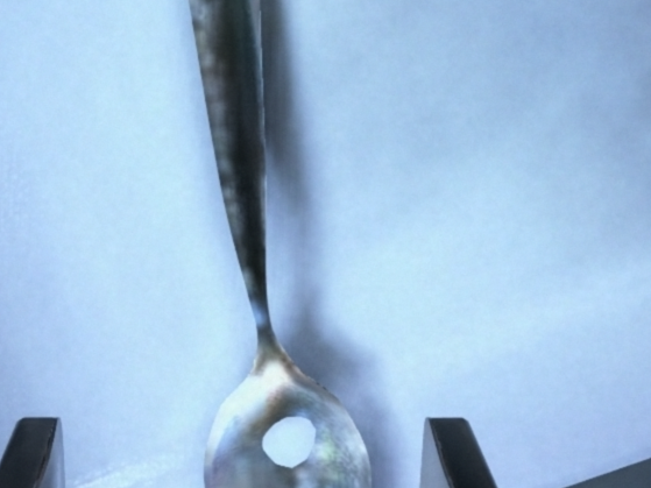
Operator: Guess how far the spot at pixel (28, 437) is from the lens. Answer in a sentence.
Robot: The depth of the spot at pixel (28, 437) is 6.3 inches.
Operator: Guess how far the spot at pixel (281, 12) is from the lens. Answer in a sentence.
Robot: The depth of the spot at pixel (281, 12) is 8.3 inches.
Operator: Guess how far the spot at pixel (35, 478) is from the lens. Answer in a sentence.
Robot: The depth of the spot at pixel (35, 478) is 5.9 inches.
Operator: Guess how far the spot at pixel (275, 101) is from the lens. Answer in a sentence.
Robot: The depth of the spot at pixel (275, 101) is 8.5 inches.
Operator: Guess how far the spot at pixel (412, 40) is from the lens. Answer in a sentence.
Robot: The depth of the spot at pixel (412, 40) is 8.3 inches.
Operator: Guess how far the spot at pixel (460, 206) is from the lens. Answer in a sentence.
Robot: The depth of the spot at pixel (460, 206) is 8.7 inches.
